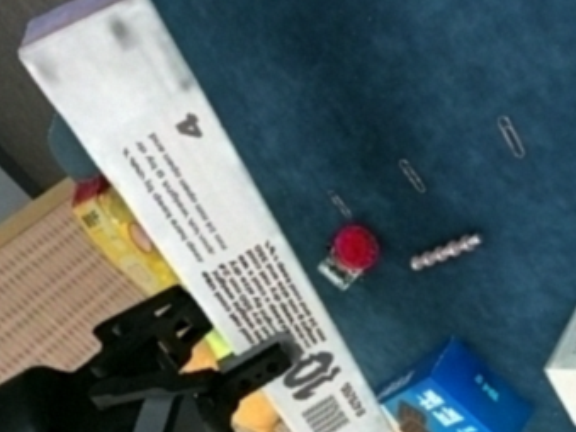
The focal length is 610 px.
Is it the case that the spot at column 70, row 390 is closer to the camera than the spot at column 359, row 254? True or false?
Answer: true
If I'm looking through this camera, how far away is the blue cookie box at column 461, row 412? A rough figure will do.
Answer: 50 centimetres
When you look at this picture and think about how far things are from the camera, which would you say is nearer, the spot at column 21, row 317 or the spot at column 189, row 210?
Answer: the spot at column 189, row 210
Need the closer of the spot at column 218, row 400 and the spot at column 206, row 330 to the camera.
Answer: the spot at column 218, row 400
